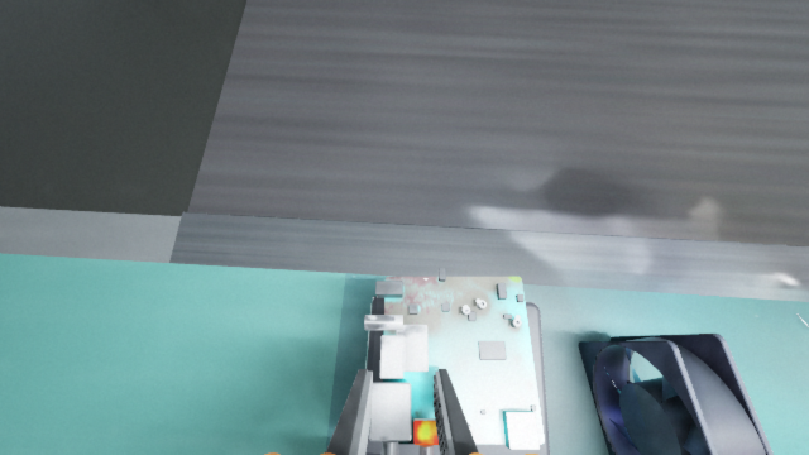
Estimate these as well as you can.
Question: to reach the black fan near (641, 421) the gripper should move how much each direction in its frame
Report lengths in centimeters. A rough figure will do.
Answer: 19 centimeters right; 8 centimeters down; 8 centimeters forward

